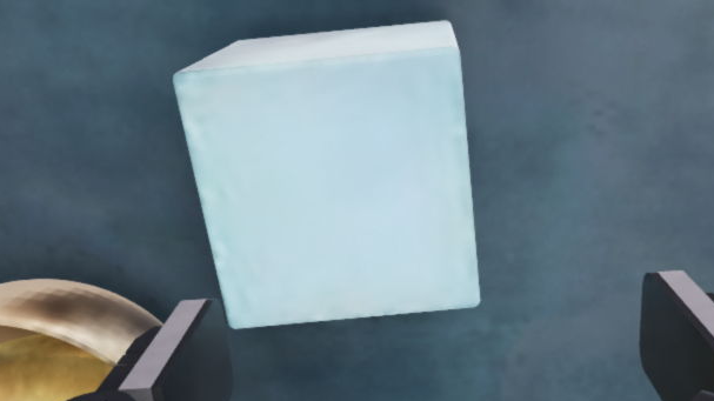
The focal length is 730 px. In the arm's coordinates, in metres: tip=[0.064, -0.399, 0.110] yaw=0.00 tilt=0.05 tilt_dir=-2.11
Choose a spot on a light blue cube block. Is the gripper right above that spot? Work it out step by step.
Light blue cube block: at (339, 149)
Spot straight below the gripper: (432, 240)
Error right in the picture ≈ -0.023 m
Error up in the picture ≈ 0.026 m
Picture right, in the arm's axes = (cos(yaw), sin(yaw)) = (cos(0.00), sin(0.00)) = (1.000, 0.000)
Picture up, in the arm's axes = (-sin(yaw), cos(yaw)) = (0.000, 1.000)
Move = error right × picture right + error up × picture up = -0.023 × (1.000, 0.000) + 0.026 × (0.000, 1.000) = (-0.023, 0.026) m
New position = tip + move = (0.064, -0.399) + (-0.023, 0.026) = (0.041, -0.373) m
Distance to move = √((-0.023)² + 0.026²) = 0.035 m
Lined up (within 0.02 m)? 0.035 ≥ 0.02, so no
